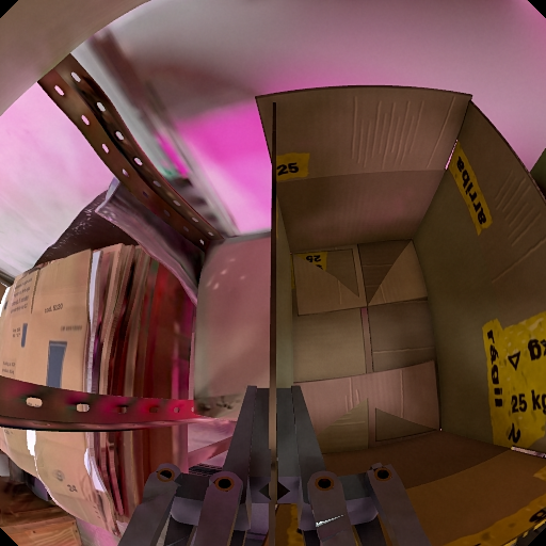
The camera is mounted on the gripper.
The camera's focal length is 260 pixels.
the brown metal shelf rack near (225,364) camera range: 36.6 cm
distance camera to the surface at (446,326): 27.4 cm
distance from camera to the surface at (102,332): 33.7 cm
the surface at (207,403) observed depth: 34.2 cm
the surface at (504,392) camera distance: 14.4 cm
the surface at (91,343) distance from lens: 31.6 cm
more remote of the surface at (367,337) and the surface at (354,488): the surface at (367,337)
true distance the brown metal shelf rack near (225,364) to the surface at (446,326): 31.6 cm
